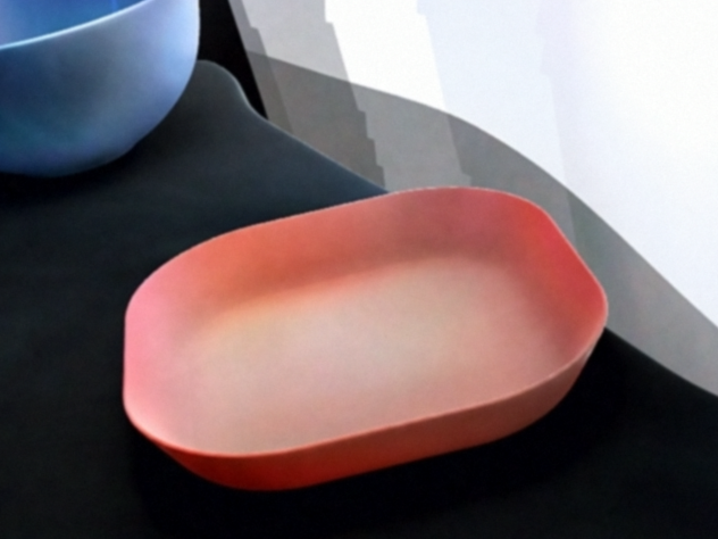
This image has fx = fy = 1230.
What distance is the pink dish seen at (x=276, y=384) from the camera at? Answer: Close to 358 millimeters.
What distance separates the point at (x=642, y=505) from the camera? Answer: Estimated at 288 millimeters.
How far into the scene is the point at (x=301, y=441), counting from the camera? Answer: About 330 millimeters.
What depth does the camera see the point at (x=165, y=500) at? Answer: That's 323 millimeters.
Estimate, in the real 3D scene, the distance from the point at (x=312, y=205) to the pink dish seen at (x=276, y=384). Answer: That's roughly 128 millimeters.
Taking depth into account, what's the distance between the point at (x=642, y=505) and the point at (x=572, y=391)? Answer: About 51 millimeters apart.
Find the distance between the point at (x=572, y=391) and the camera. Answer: About 334 millimeters.
